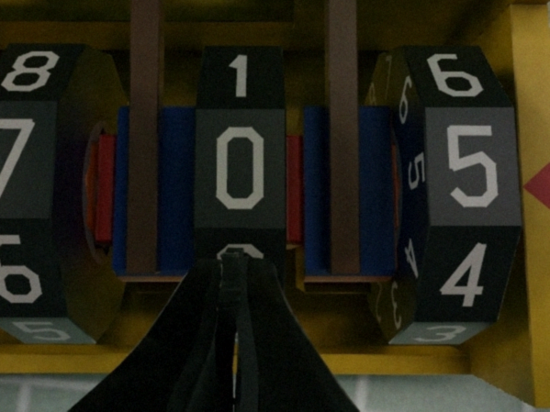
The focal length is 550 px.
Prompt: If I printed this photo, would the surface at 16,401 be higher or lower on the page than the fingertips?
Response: In the photo, the surface at 16,401 appears lower than the fingertips.

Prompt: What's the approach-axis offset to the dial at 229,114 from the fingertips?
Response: Estimated 2.2 centimeters.

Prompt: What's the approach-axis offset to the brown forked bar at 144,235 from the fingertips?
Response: Estimated 2.4 centimeters.

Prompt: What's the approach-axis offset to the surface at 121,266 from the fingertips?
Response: Estimated 2.7 centimeters.

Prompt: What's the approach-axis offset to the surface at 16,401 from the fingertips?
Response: Estimated 4.9 centimeters.

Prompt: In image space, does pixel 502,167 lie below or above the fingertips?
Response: In the camera image, pixel 502,167 is above the fingertips.

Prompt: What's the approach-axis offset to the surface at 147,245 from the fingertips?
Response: Estimated 2.3 centimeters.

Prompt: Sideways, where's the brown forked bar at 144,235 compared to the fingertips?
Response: 1.8 centimeters to the left, roughly.

